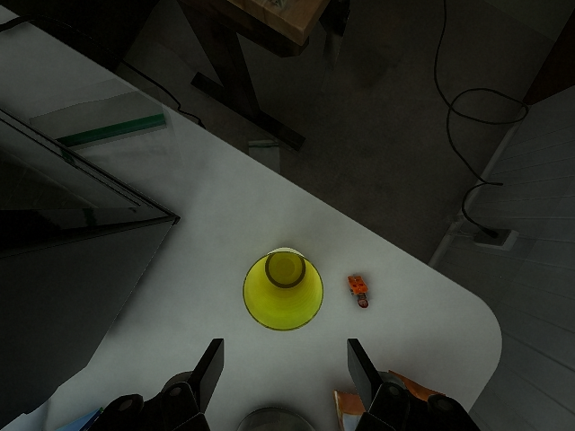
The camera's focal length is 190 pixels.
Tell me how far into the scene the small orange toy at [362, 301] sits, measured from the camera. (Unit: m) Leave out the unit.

0.255

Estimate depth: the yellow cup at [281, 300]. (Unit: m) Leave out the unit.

0.233

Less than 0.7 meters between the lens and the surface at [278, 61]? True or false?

False

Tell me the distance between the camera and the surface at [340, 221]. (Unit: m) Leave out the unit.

0.265

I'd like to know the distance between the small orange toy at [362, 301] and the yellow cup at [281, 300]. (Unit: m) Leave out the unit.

0.110

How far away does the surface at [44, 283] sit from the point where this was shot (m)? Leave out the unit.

0.135

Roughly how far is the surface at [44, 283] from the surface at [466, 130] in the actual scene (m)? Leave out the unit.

1.486

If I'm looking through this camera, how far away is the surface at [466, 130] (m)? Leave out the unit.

0.996

